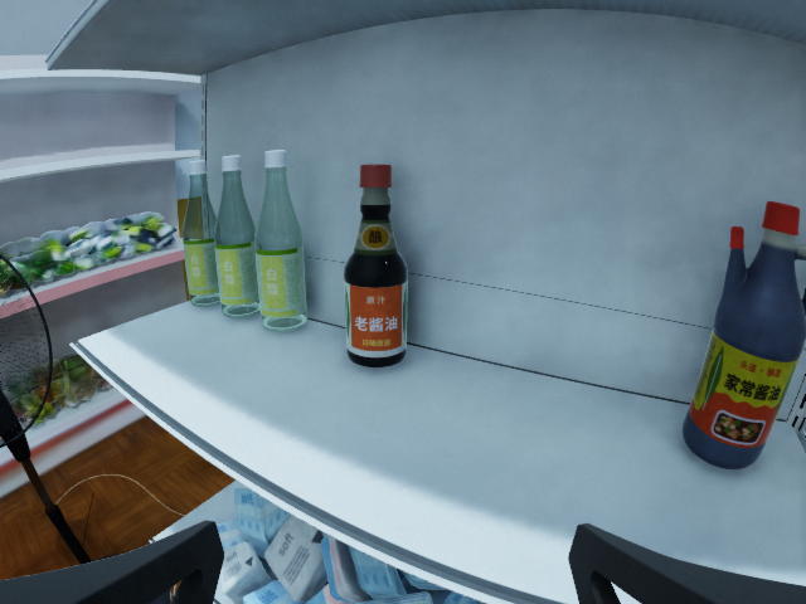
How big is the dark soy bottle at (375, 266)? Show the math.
Real size ≈ 19.1 cm
Endpoints: (375, 187), (375, 367)
Size in the image = 367 - 187 = 180 px
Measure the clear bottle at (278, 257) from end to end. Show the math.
Real size ≈ 21.7 cm
Endpoints: (274, 167), (283, 332)
Size in the image = sqrt((283 - 274)^2 + (332 - 167)^2) = 165 px
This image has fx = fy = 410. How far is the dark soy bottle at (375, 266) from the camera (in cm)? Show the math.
Depth = focal length * real size / size in the image = 410 * 19.1 / 180 = 43.5 cm
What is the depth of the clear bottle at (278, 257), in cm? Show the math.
Depth = focal length * real size / size in the image = 410 * 21.7 / 165 = 53.9 cm
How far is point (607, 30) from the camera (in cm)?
29.8
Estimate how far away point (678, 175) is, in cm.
30.9
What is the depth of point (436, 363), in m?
0.464
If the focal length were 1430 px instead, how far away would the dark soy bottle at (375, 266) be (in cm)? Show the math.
Depth = focal length * real size / size in the image = 1430 * 19.1 / 180 = 151.7 cm
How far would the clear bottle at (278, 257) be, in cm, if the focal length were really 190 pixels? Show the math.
Depth = focal length * real size / size in the image = 190 * 21.7 / 165 = 25.0 cm
